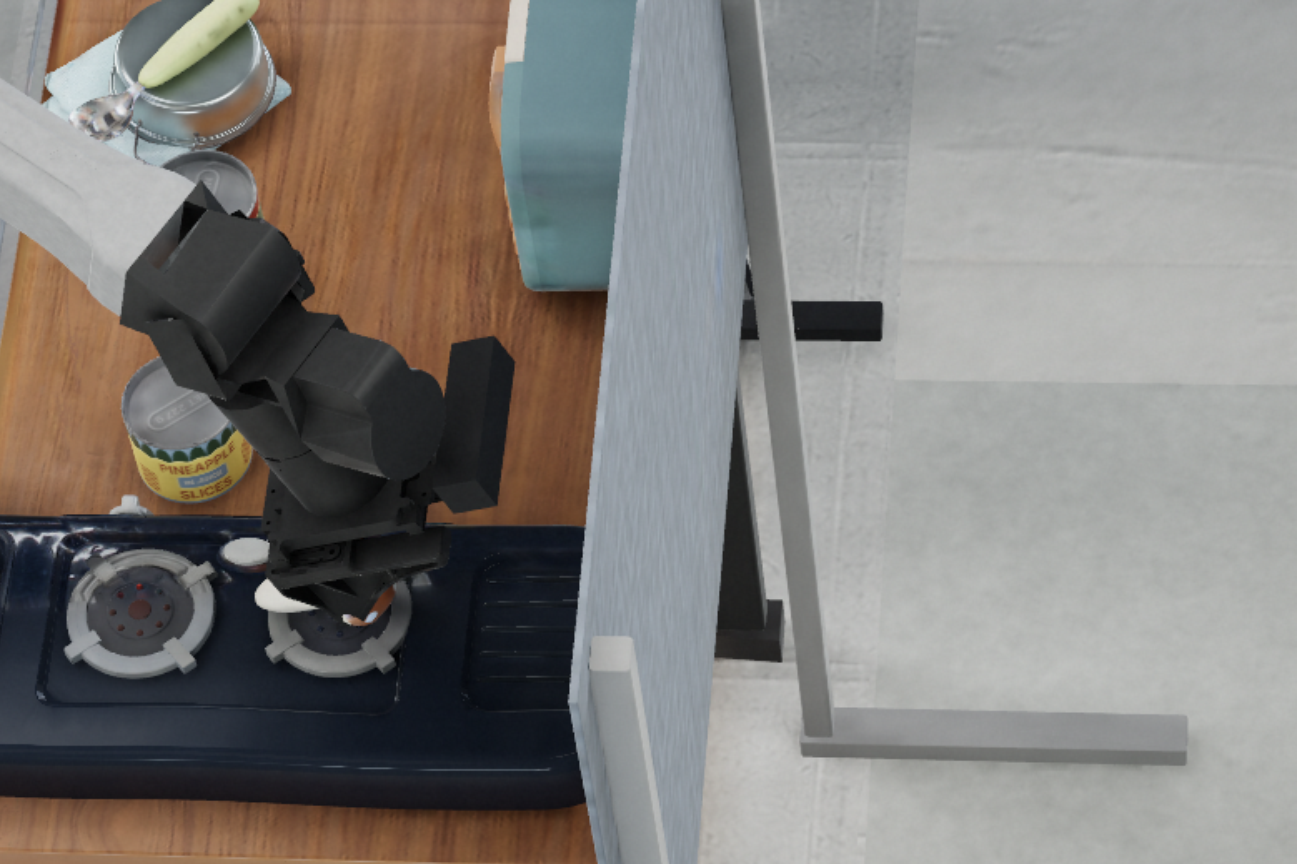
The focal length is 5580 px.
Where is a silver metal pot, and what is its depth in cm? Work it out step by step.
Position in the image: (238, 72)
Endpoints: (182, 71), (228, 141)
Size in the image = √((228 − 182)² + (141 − 71)²) = 84 px
Real size ≈ 4.9 cm
Depth = focal length × real size ÷ size in the image = 5580 × 4.9 ÷ 84 = 325.5 cm
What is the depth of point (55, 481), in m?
3.161
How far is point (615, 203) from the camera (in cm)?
309.2
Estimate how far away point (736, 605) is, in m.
3.796
